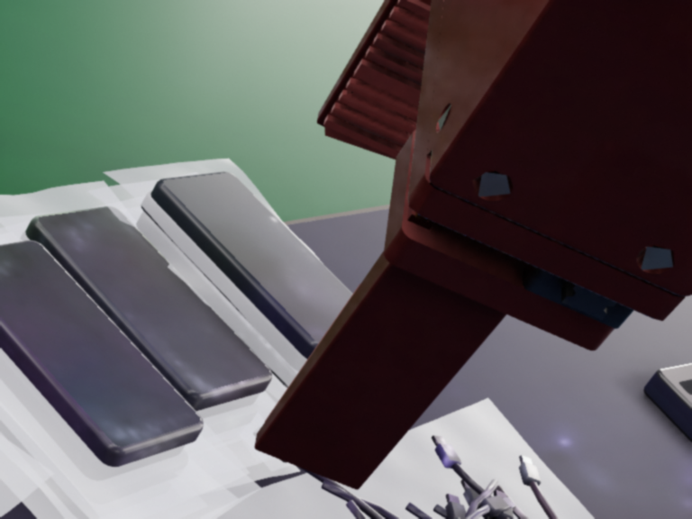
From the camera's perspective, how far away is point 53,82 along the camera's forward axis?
1103mm

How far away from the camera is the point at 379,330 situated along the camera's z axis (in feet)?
0.958

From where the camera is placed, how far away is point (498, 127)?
0.229m

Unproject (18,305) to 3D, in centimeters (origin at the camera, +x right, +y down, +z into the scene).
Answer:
(-15.5, 2.2, 80.1)

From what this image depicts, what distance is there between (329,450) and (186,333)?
541mm

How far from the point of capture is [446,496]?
91.4cm

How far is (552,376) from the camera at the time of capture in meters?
1.108

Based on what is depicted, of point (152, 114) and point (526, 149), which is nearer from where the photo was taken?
point (526, 149)

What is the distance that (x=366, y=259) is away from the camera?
3.630ft

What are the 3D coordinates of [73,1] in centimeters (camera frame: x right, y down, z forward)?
(-19.5, -18.5, 121.1)

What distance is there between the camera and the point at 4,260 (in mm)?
824

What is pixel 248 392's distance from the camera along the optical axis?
85.1cm

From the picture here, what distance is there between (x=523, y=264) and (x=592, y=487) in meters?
0.786

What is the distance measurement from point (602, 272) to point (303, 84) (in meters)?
1.062

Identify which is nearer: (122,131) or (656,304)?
(656,304)

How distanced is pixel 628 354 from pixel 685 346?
0.253 ft

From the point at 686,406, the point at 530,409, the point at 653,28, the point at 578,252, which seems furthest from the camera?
the point at 686,406
